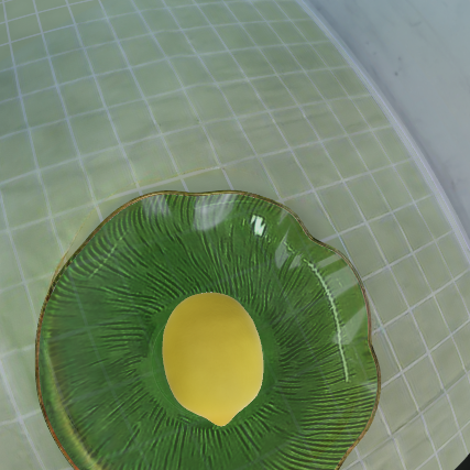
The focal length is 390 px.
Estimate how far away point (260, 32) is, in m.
0.392
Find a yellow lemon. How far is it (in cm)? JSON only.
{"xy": [196, 364], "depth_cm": 20.6}
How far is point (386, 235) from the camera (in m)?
0.333
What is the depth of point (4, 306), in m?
0.252
